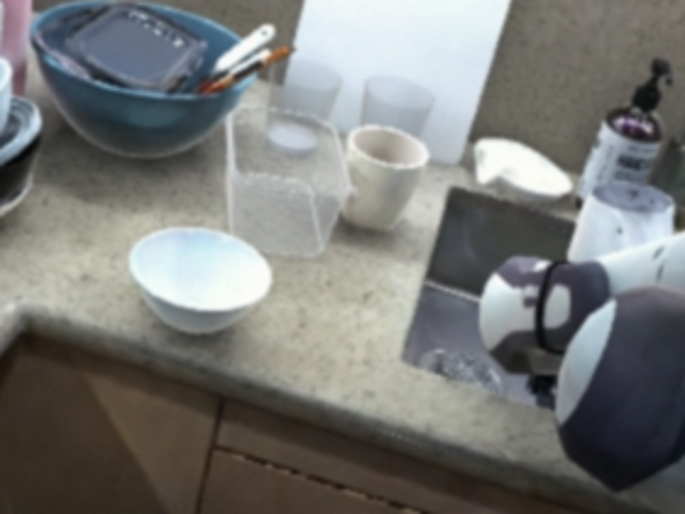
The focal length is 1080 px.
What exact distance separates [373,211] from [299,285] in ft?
0.470

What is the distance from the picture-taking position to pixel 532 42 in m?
1.393

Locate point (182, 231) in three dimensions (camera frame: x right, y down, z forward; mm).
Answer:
(-151, -25, 1026)

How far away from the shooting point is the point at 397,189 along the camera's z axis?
46.35 inches

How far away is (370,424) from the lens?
95.6cm

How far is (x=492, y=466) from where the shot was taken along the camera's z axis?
3.110 feet

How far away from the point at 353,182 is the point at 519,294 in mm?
376

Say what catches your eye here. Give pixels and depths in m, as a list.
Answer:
- beige cup (390, 187): 1.173 m

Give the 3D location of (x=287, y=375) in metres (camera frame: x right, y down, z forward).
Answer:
(-0.049, 0.106, 0.978)

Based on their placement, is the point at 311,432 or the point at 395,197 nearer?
the point at 311,432

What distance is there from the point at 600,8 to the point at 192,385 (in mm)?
735

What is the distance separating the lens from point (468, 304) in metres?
1.421

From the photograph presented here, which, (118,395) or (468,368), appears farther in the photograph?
(468,368)

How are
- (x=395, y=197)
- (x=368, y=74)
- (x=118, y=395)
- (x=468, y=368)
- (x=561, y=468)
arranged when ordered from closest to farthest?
(x=561, y=468), (x=118, y=395), (x=395, y=197), (x=468, y=368), (x=368, y=74)

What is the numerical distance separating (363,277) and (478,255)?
307 millimetres

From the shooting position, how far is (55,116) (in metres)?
1.280

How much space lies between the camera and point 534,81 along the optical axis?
4.654ft

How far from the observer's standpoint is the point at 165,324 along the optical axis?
1.000 meters
